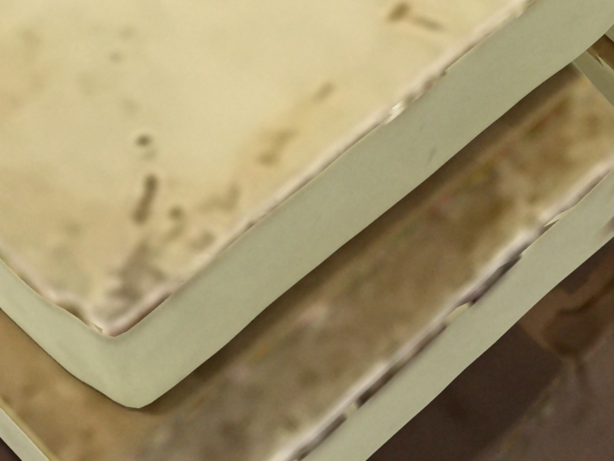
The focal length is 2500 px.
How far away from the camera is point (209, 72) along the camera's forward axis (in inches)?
18.18

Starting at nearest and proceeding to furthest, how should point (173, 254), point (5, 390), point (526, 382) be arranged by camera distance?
1. point (173, 254)
2. point (5, 390)
3. point (526, 382)

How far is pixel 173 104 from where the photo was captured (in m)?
0.460

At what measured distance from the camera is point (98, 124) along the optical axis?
0.459 metres

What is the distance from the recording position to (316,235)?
0.482 m

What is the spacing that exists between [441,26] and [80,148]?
0.071 m

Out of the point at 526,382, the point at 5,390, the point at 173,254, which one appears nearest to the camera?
the point at 173,254

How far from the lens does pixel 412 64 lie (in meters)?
0.461

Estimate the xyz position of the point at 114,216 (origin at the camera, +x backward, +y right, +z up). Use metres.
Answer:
(-0.452, -0.035, 0.002)

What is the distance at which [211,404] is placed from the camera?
0.490 meters

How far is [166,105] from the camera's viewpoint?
46.0 centimetres

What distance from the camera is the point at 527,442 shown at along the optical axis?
586mm

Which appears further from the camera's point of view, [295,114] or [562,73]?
[562,73]

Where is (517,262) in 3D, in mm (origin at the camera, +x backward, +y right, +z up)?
(-503, 42, -6)

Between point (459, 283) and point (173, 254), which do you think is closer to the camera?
point (173, 254)

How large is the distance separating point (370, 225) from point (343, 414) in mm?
40

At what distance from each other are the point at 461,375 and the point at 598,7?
12.6 centimetres

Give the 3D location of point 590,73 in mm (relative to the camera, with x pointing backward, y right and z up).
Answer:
(-576, 65, 36)

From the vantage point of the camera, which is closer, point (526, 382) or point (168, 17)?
point (168, 17)

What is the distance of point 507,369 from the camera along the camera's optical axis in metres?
0.593

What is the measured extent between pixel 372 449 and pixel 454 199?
61 mm

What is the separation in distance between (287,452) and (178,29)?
0.281ft

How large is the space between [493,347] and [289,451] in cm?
12.0
